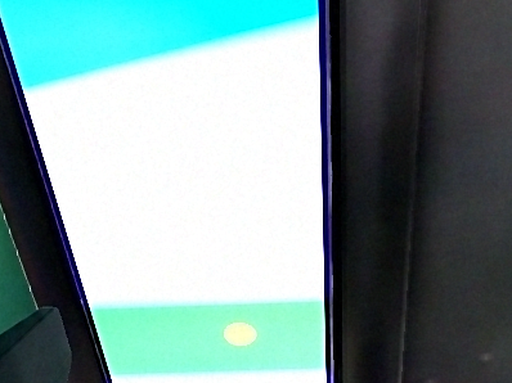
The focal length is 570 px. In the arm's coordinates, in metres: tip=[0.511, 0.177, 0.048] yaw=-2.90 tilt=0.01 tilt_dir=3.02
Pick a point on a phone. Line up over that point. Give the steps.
Phone: at (189, 181)
Spot straight below the gripper: (297, 190)
Offset right in the image ≈ -0.028 m
Offset up in the image ≈ 0.004 m
Image right, in the arm's axes = (cos(yaw), sin(yaw)) = (cos(-2.90), sin(-2.90)) = (-0.971, -0.239)
Image up, in the arm's axes = (-sin(yaw), cos(yaw)) = (0.239, -0.971)
Move = offset right × image right + offset up × image up = -0.028 × (-0.971, -0.239) + 0.004 × (0.239, -0.971) = (0.028, 0.003) m
New position = tip + move = (0.511, 0.177) + (0.028, 0.003) = (0.539, 0.180) m
Length of the move = √(0.028² + 0.003²) = 0.028 m
Already lined up (within 0.02 m)? 0.028 ≥ 0.02, so no
